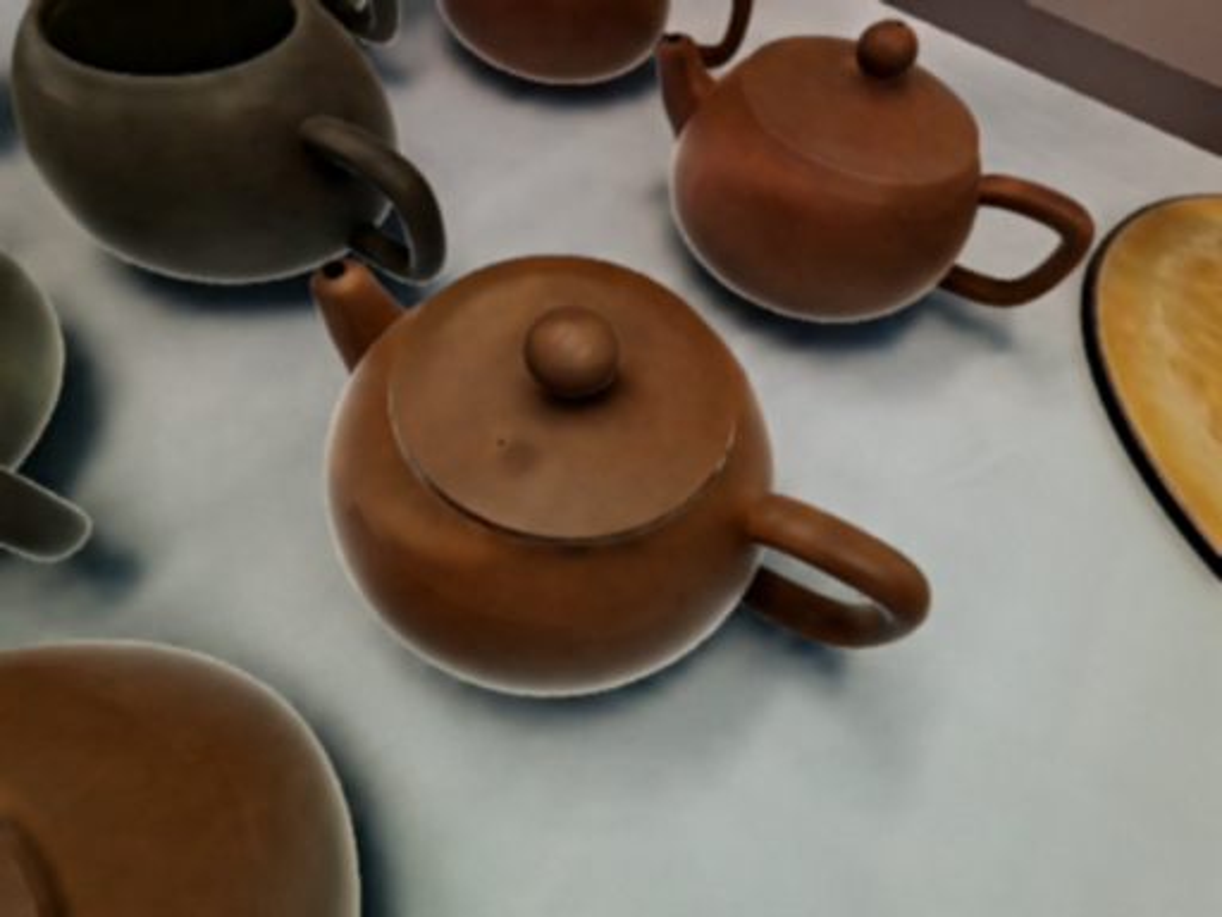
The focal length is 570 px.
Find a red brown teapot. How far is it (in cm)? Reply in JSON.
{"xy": [741, 213], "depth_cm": 13.1}
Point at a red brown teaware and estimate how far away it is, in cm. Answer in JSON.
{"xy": [862, 101], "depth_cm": 12.4}
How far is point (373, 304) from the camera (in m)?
0.09
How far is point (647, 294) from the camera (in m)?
0.09
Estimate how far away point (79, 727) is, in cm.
6.2
